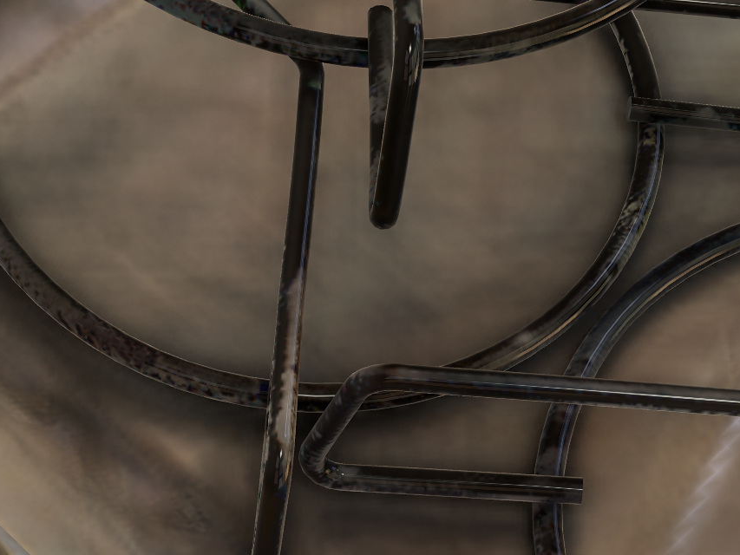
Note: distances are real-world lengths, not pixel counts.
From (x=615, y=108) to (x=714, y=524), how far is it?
0.09 metres

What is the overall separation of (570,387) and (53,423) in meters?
0.09

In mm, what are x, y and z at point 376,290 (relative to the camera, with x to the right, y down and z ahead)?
(1, 2, 419)

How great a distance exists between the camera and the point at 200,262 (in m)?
0.42

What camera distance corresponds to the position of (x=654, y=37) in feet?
1.49

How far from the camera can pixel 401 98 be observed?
34.2 centimetres

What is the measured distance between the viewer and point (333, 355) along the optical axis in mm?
411

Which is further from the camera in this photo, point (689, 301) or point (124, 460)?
point (689, 301)

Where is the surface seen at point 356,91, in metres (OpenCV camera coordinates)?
(-0.003, -0.036, 0.445)

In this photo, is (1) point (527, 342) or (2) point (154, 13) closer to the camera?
(1) point (527, 342)

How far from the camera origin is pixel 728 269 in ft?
1.40

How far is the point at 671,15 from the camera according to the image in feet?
1.50

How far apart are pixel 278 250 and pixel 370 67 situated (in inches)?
2.21

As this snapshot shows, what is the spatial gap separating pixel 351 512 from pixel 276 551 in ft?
0.11

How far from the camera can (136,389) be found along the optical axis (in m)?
0.41

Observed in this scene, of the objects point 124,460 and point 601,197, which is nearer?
point 124,460

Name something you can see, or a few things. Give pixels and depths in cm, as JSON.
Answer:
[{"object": "stove rack", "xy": [389, 57], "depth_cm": 37.8}]

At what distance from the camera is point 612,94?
1.467 ft
